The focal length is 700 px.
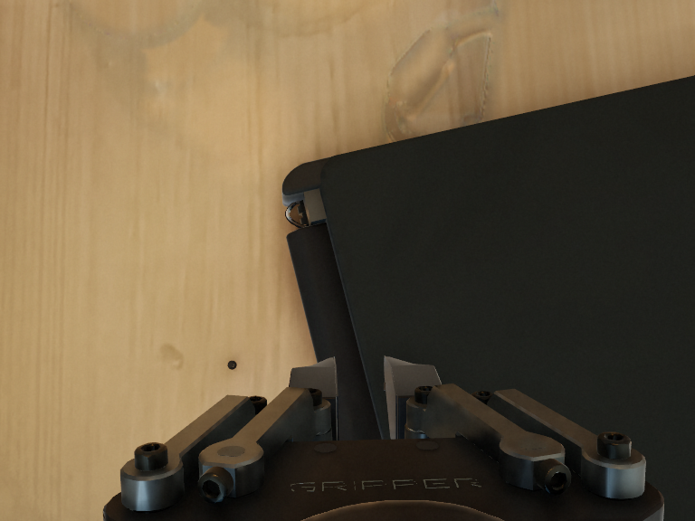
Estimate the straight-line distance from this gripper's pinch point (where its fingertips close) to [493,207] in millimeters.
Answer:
88

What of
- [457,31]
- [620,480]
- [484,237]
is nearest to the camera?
[620,480]

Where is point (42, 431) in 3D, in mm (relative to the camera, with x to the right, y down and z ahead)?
(-121, 68, 280)

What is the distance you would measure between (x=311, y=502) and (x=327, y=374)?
0.076 metres

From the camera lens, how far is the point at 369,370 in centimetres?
26.2

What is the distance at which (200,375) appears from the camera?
0.287 meters

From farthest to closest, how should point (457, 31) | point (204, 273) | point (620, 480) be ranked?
point (457, 31) > point (204, 273) > point (620, 480)

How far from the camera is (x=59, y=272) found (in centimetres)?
29.0

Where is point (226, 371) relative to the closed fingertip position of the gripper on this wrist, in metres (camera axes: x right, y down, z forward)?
(-0.053, 0.010, 0.054)

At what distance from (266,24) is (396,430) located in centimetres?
20.7

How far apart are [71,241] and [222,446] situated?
0.645ft

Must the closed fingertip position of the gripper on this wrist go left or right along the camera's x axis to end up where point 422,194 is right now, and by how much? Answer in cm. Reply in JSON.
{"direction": "right", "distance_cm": 2.6}

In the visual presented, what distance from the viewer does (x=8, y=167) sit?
0.969 feet

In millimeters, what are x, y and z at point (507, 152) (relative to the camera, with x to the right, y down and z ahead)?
(63, -43, 279)

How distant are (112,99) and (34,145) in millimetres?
38

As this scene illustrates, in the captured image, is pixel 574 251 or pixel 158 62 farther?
pixel 158 62

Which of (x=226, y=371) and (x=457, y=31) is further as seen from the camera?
(x=457, y=31)

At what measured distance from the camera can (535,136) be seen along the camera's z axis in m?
0.281

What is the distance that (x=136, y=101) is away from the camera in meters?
0.303

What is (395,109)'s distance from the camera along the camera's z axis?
12.21 inches

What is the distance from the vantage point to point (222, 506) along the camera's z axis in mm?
115

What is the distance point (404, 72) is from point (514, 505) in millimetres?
234

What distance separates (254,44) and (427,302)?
0.139 m

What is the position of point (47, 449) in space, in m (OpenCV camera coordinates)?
(-0.119, 0.075, 0.279)

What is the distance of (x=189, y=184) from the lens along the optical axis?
0.299 metres

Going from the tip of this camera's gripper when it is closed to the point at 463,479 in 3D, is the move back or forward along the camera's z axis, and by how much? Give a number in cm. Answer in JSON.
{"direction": "back", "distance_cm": 11.0}

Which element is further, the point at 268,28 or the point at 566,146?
the point at 268,28
